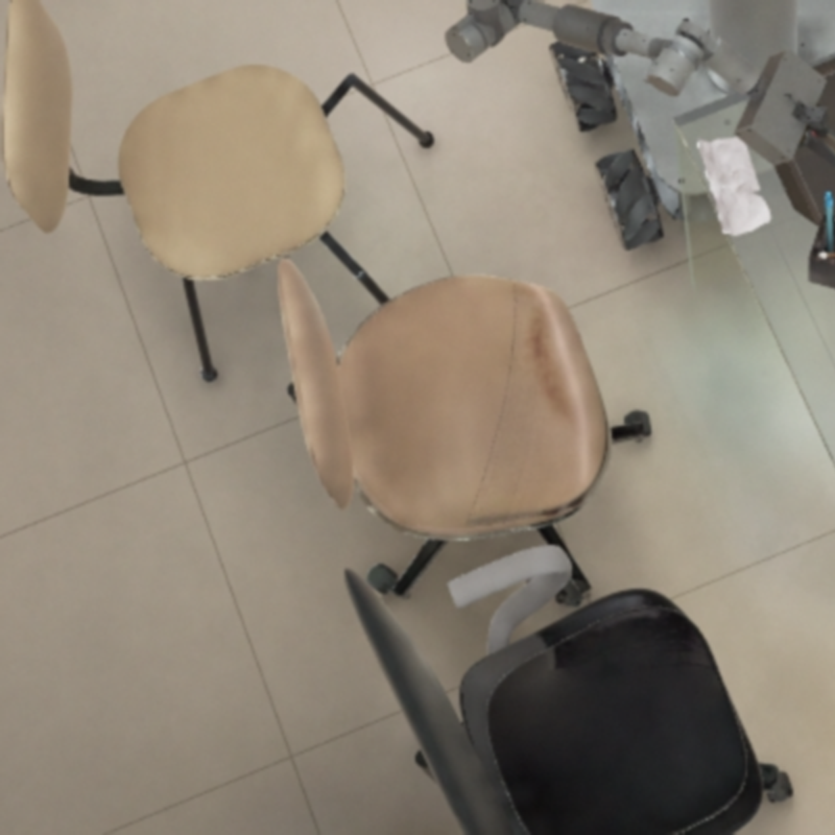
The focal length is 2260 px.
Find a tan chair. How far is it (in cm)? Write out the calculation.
Location: (416, 397)
Edge pixels: (450, 540), (470, 273)
Apparent size = √((470 − 450)² + (540 − 273)²) = 268 px
Real size ≈ 45.9 cm
Distance = focal length × real size / apparent size = 2260 × 45.9 / 268 = 387.1 cm
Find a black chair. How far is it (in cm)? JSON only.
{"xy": [637, 706], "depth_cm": 353.8}
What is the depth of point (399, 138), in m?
4.437
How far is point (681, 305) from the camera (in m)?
4.302
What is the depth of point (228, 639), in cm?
414.9
